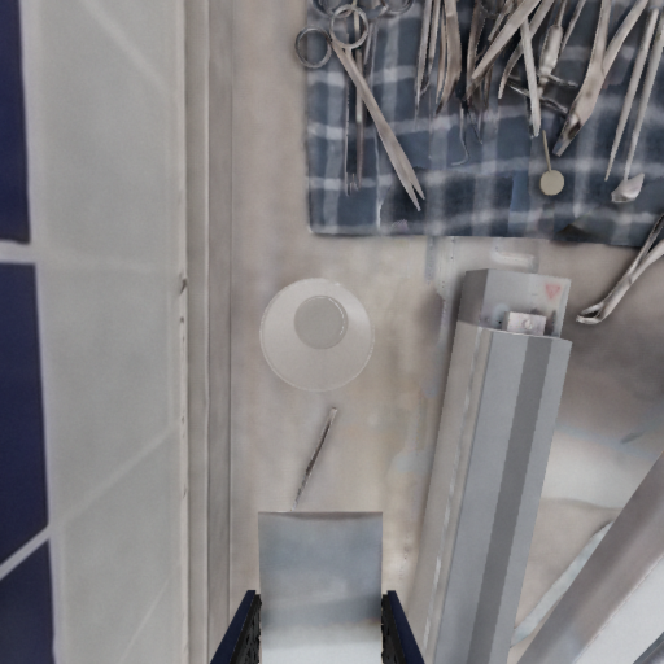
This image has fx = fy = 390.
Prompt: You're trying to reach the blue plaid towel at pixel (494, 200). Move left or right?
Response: Right

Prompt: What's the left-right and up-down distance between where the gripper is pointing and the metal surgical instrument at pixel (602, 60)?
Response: Right: 206 mm; up: 338 mm

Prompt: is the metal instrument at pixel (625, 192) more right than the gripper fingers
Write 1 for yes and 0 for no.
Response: 1

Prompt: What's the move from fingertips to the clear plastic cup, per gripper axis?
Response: Left: 8 mm; up: 125 mm; forward: 141 mm

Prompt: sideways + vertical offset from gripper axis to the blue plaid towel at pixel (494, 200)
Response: Right: 134 mm; up: 244 mm

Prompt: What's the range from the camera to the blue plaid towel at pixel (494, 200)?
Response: About 310 mm

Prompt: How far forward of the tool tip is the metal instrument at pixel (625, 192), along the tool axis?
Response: About 112 mm

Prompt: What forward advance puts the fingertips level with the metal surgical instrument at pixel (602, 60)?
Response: About 84 mm

